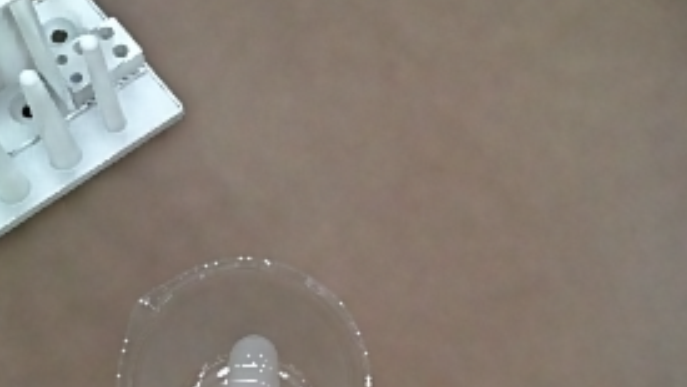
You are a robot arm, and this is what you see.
The camera sees the spot at pixel column 311, row 56 at a depth of 41.3 cm.
Of the two, the spot at pixel column 395, row 365 and the spot at pixel column 443, row 11, the farther is the spot at pixel column 443, row 11.
Measured in 3D, the distance from the spot at pixel column 443, row 11 to the spot at pixel column 223, row 116 is 13.0 cm.
The camera is separated from the spot at pixel column 223, row 116 by 39.3 cm.
The camera sees the spot at pixel column 533, row 328 at a depth of 36.1 cm.
